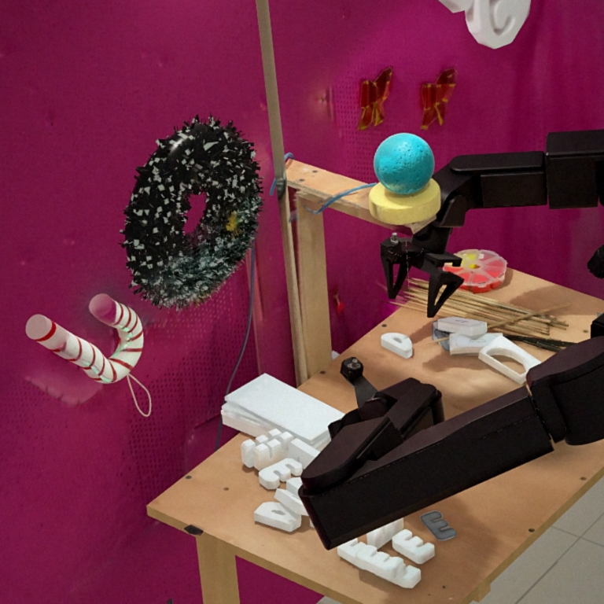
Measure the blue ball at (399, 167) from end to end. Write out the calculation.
Real size ~ 8.8 cm
Opposite edges: (383, 184), (425, 142)
Size in the image = sqrt((425 - 383)**2 + (184 - 142)**2) = 59 px
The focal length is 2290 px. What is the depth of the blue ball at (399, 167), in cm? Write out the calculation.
Depth = focal length * real size / size in the image = 2290 * 8.8 / 59 = 341.6 cm
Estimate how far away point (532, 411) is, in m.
3.01
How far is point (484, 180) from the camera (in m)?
3.60
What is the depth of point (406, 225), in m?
3.37
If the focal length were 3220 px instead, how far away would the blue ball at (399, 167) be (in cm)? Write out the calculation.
Depth = focal length * real size / size in the image = 3220 * 8.8 / 59 = 480.3 cm
